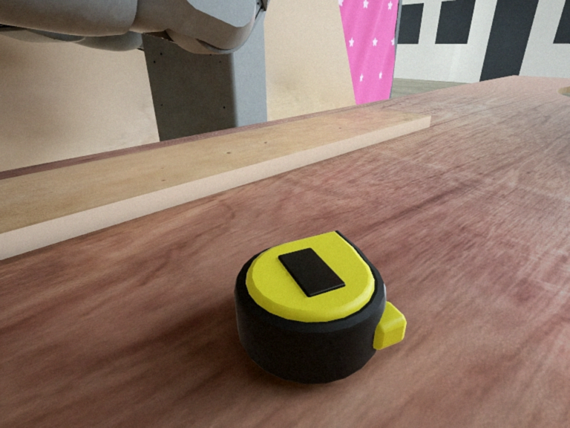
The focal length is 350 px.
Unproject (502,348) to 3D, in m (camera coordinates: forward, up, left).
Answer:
(0.161, -0.062, -0.100)

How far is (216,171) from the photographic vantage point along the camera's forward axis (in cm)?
33.1

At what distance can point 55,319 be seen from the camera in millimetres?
181

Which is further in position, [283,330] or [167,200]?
[167,200]

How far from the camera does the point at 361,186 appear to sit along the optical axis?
341 millimetres

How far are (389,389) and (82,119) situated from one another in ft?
3.930

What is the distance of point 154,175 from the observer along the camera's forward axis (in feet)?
1.055

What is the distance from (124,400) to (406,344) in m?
0.124

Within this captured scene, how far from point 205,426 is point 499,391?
117mm

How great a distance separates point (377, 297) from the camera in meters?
0.144

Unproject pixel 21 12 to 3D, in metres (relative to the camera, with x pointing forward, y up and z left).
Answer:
(0.298, 0.172, 0.225)

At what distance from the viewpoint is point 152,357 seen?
158 mm

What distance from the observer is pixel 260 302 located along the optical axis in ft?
0.457

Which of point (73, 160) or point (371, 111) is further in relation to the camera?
point (371, 111)

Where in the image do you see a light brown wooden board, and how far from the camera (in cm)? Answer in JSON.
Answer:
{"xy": [256, 154], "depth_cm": 37.9}

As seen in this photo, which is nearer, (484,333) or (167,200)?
(484,333)

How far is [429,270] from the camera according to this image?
21.6 cm

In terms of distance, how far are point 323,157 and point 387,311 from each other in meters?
0.290
